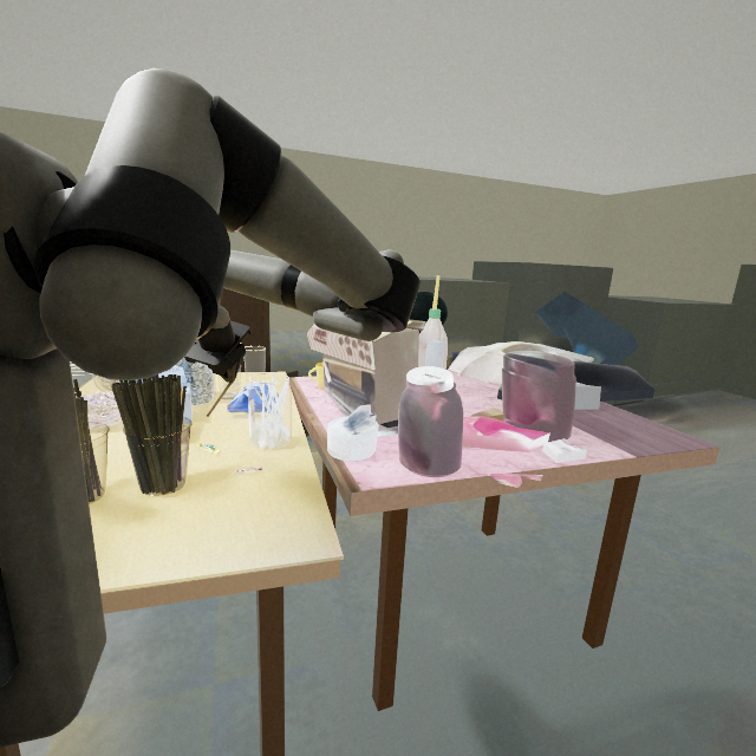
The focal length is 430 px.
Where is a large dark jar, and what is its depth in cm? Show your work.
Location: (436, 416)
Opposite edges: (431, 393), (431, 476)
Apparent span = 476 - 393 = 83 px
Actual span ≈ 17.1 cm
Depth = focal length × actual span / apparent span = 430 × 17.1 / 83 = 88.6 cm
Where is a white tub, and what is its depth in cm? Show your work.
Location: (363, 441)
Opposite edges: (327, 436), (376, 442)
Apparent span = √((376 - 327)² + (442 - 436)²) = 49 px
Actual span ≈ 11.0 cm
Depth = focal length × actual span / apparent span = 430 × 11.0 / 49 = 96.5 cm
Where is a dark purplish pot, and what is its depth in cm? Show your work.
Location: (532, 378)
Opposite edges: (539, 352), (539, 431)
Apparent span = 431 - 352 = 79 px
Actual span ≈ 20.3 cm
Depth = focal length × actual span / apparent span = 430 × 20.3 / 79 = 110.5 cm
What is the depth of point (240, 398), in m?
1.152
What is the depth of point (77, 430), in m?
0.328
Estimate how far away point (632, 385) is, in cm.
152.4
